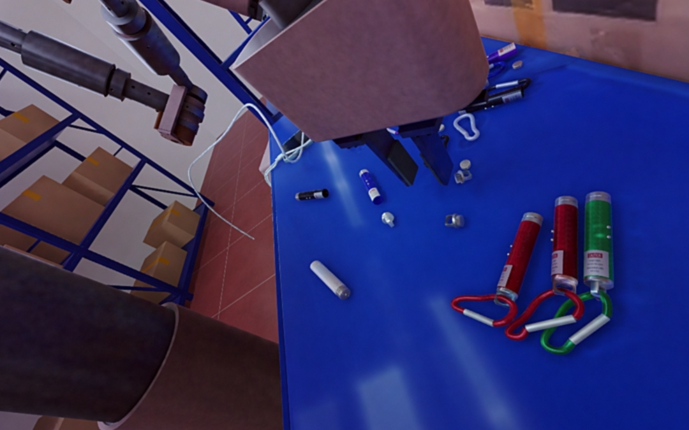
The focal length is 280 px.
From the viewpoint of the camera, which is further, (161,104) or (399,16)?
(161,104)

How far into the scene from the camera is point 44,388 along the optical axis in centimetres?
30.0

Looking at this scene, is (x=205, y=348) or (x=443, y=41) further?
(x=205, y=348)

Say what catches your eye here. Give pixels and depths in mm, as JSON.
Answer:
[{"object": "white laser pointer", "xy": [332, 279], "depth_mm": 285}, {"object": "red cylinder", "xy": [561, 234], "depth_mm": 191}]

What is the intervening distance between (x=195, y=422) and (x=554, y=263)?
19.81 inches

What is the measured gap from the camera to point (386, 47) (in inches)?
5.09

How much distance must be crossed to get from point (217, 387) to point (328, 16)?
50.3 centimetres

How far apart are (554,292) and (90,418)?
1.725 feet

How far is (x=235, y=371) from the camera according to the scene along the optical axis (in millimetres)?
456

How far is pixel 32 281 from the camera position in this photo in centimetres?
30.6

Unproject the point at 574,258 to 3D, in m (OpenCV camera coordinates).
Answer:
(0.142, 0.026, 0.181)

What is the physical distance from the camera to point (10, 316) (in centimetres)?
28.0

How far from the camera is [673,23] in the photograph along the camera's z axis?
19.5cm

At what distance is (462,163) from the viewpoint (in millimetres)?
284

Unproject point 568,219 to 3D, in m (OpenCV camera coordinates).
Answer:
(0.149, 0.002, 0.194)

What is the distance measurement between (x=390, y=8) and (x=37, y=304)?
446 millimetres

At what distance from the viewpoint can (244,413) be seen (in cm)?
46.2

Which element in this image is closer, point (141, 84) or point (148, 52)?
point (148, 52)
